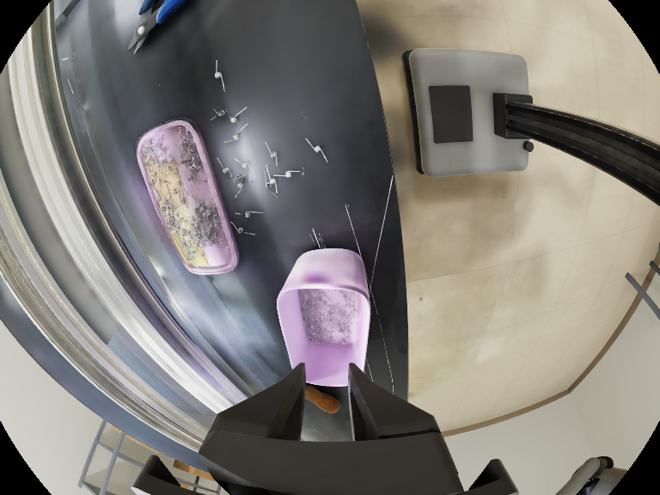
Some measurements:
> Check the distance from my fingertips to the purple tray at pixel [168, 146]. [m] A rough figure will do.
0.20 m
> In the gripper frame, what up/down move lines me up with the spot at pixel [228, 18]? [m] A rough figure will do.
0.23 m up
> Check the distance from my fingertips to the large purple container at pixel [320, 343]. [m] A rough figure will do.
0.16 m
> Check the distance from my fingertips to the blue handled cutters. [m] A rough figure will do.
0.28 m
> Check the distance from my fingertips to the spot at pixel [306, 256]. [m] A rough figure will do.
0.10 m
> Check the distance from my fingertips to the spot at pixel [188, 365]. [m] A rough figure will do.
0.10 m
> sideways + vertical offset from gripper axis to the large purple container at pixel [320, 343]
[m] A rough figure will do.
0.01 m to the left, 0.07 m down
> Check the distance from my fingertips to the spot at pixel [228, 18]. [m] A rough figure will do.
0.24 m
